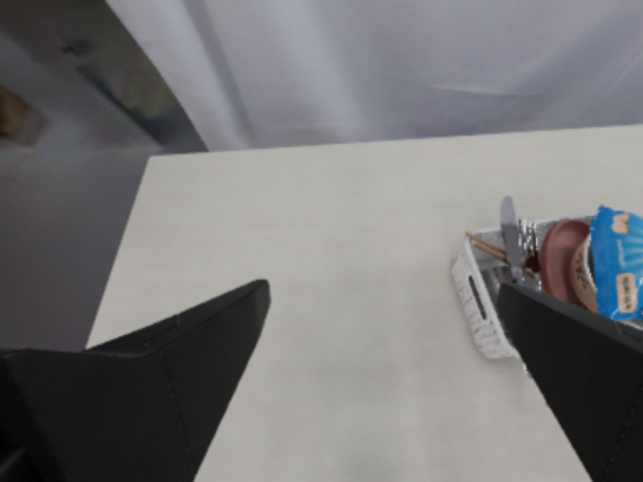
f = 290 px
Operator: What distance is the blue chip bag located at [635, 271] from the camera at? Round it. Write numbers in words.
Robot: twenty-three centimetres
Operator: I'd like the distance from the camera to the white basket located at [459, 276]. Round it. Write numbers in words.
Robot: thirty-seven centimetres
Operator: I'm trying to tell which is farther from the camera, pixel [139, 228] or pixel [575, 218].
Robot: pixel [139, 228]
Operator: Please report the distance between the lens and pixel [456, 169]. Round it. Write numbers in words.
Robot: forty-eight centimetres
